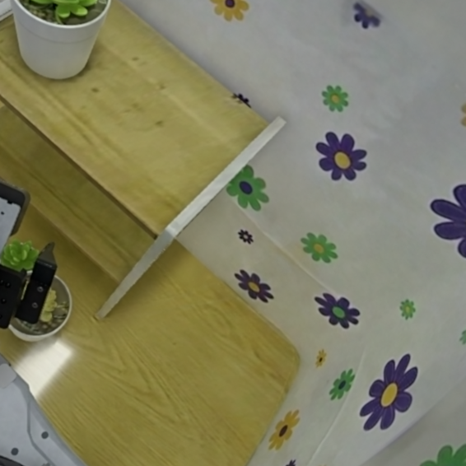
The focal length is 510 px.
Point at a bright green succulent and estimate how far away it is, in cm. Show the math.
Position in the image: (58, 34)
Endpoints: (15, 21), (110, 1)
Size in the image = √((110 − 15)² + (21 − 1)²) = 97 px
Real size ≈ 8.9 cm
Distance = focal length × real size / size in the image = 510 × 8.9 / 97 = 46.8 cm
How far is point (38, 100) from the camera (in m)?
0.51
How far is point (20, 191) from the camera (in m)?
0.41
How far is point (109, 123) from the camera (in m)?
0.53
